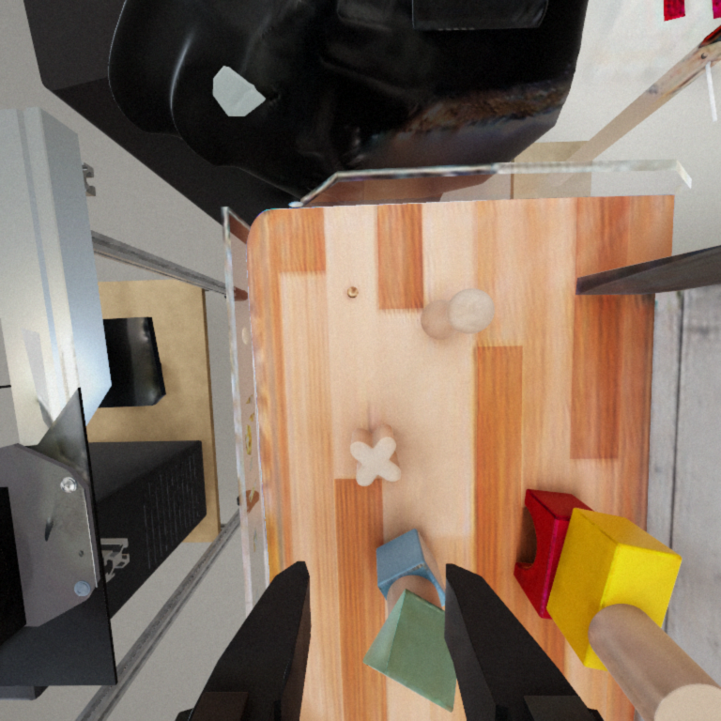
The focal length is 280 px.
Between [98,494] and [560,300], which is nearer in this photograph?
[560,300]

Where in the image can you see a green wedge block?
(414,641)

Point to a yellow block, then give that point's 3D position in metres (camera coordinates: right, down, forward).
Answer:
[632, 571], at (0.119, 0.092, 0.122)

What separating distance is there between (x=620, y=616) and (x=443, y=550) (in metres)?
0.088

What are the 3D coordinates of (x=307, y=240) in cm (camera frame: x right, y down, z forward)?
(-3.3, -7.4, 17.3)

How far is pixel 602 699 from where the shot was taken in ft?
0.623

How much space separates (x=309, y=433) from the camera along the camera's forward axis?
18.2cm

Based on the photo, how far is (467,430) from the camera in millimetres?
179

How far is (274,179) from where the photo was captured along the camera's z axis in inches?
13.33

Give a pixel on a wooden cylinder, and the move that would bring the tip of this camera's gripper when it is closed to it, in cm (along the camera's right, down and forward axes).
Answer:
[651,681], offset (9.8, 3.6, 0.7)

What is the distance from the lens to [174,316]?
1.803 feet

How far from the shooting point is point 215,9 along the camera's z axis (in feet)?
0.563

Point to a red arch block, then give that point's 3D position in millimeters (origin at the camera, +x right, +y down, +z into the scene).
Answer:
(538, 574), at (102, 123, 160)

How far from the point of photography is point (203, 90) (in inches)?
8.12

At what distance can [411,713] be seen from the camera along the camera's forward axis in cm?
19.4

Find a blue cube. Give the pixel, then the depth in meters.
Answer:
(400, 563), 0.163 meters

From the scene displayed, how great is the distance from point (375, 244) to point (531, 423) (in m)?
0.150

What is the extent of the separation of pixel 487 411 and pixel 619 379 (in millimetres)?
83

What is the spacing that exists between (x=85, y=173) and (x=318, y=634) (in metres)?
0.359

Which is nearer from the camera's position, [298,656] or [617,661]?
[298,656]

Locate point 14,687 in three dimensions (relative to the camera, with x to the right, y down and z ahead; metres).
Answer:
(-0.343, 0.324, 0.277)

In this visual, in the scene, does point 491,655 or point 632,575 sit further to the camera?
point 632,575
